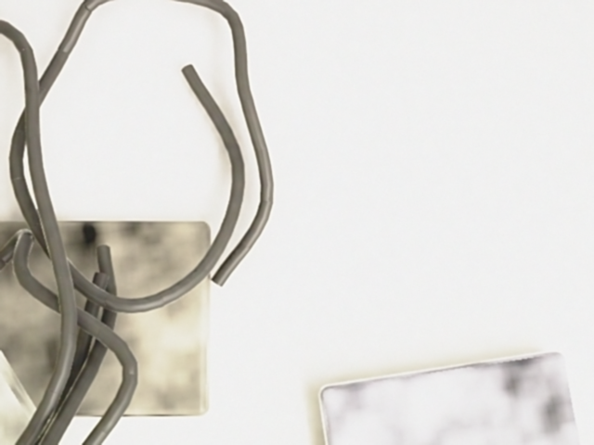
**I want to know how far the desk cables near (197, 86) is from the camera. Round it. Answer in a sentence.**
The camera is 0.31 meters from the desk cables near (197, 86).

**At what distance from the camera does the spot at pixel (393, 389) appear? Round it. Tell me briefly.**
Around 0.29 meters.

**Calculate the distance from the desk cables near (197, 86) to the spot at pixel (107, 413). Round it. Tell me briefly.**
About 0.11 meters.

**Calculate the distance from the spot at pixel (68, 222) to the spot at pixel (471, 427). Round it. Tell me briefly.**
Around 0.14 meters, point to point.

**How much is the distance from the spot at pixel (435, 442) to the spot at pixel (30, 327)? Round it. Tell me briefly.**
0.13 meters

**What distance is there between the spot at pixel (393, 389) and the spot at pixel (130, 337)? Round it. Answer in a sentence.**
I'd say 0.08 meters.

